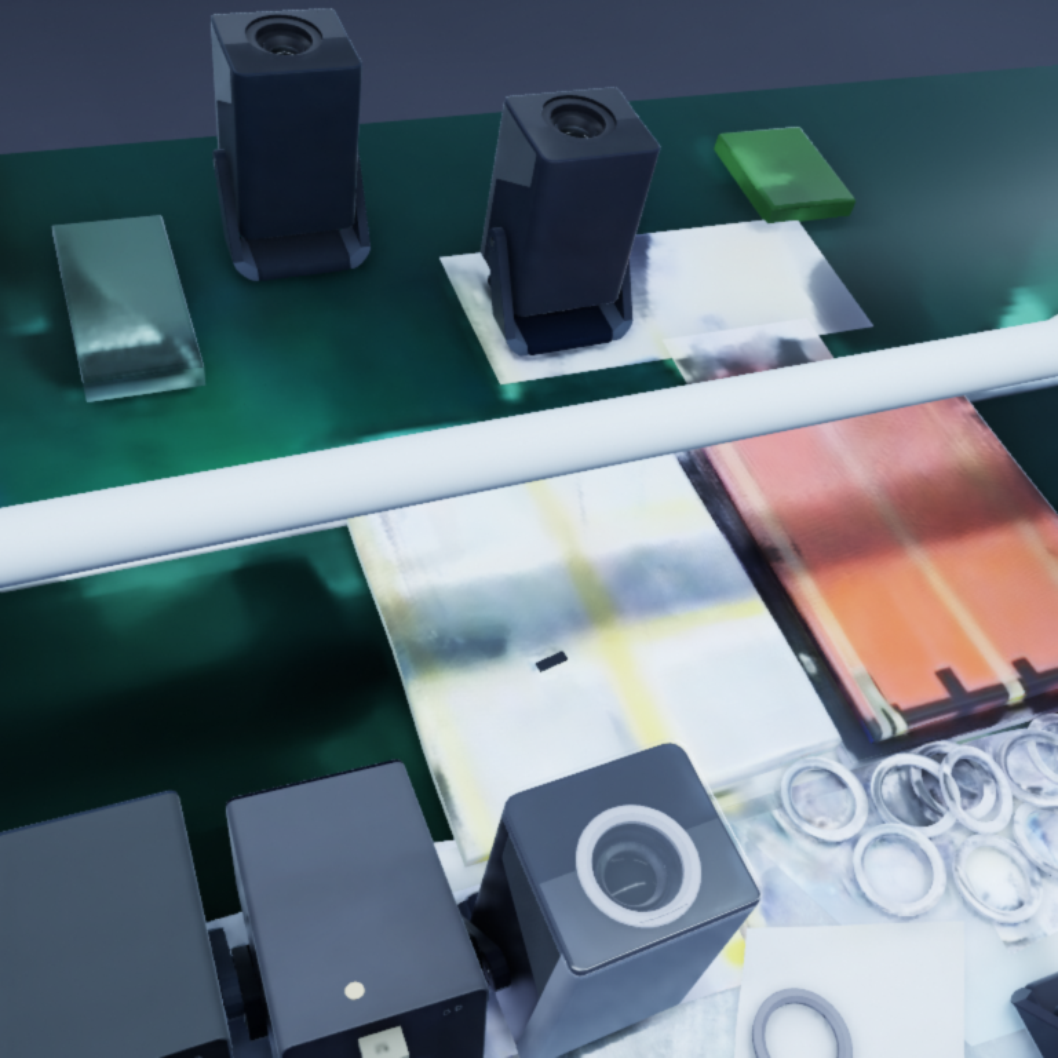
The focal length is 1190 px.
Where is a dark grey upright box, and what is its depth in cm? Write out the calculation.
Position in the image: (298, 210)
Edge pixels: (282, 11), (294, 276)
Apparent size = √((294 - 282)² + (276 - 11)²) = 265 px
Physical size ≈ 30.1 cm
Depth = focal length × physical size / apparent size = 1190 × 30.1 / 265 = 135.2 cm
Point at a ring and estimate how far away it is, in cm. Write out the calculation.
Position in the image: (858, 794)
Edge pixels: (790, 766), (856, 832)
Apparent size = √((856 - 790)² + (832 - 766)²) = 93 px
Physical size ≈ 8.5 cm
Depth = focal length × physical size / apparent size = 1190 × 8.5 / 93 = 108.8 cm
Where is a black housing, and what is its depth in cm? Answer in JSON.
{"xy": [584, 919], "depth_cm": 76.8}
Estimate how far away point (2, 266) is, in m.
1.41
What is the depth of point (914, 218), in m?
1.76
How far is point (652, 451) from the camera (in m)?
0.54
